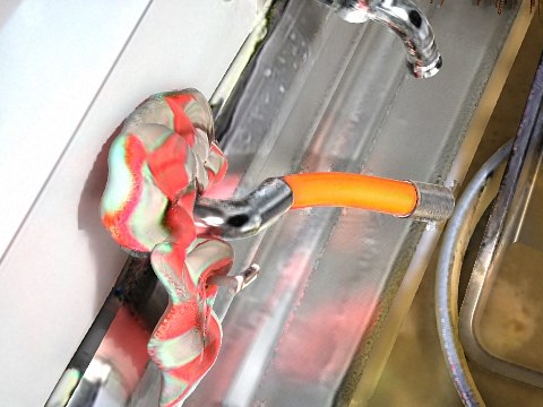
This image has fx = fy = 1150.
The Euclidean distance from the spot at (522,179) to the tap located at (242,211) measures 0.365 m.
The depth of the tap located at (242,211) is 0.584 m.
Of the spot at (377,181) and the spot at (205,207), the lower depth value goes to the spot at (205,207).
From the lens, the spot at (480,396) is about 0.848 m away.
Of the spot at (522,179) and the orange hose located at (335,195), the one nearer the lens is the orange hose located at (335,195).
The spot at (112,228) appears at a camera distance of 0.532 m.
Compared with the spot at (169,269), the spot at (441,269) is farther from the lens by 0.333 m.
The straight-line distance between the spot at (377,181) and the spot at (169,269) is 0.188 m.
